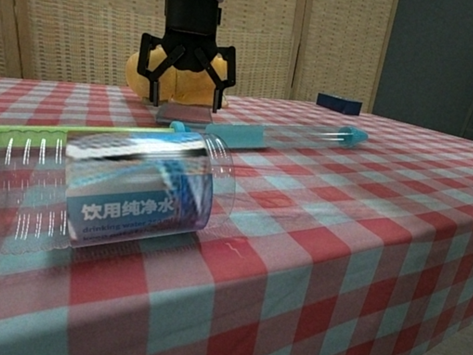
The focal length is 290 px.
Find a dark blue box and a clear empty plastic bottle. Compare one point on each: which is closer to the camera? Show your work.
Dark blue box: pixel (322, 98), depth ≈ 93.4 cm
Clear empty plastic bottle: pixel (39, 178), depth ≈ 12.0 cm
Comparison: 12.0 < 93.4
Closer: clear empty plastic bottle
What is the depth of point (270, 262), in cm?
16.2
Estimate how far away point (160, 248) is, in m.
0.161
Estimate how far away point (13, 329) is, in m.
0.107
